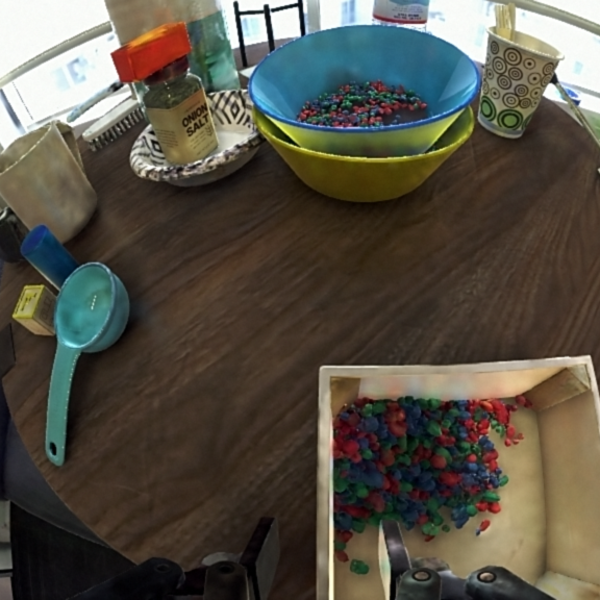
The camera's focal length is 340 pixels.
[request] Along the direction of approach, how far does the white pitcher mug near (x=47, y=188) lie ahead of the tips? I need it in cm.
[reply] 5.4 cm.
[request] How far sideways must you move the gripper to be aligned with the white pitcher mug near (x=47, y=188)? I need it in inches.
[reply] 9.7 in to the left.
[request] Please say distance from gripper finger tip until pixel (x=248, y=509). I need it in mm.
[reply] 62 mm.
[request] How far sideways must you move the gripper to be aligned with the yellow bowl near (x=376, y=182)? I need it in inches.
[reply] 1.1 in to the right.
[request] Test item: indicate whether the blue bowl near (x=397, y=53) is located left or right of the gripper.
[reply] Right.
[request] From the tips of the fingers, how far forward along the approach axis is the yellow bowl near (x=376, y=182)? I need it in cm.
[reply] 7.7 cm.
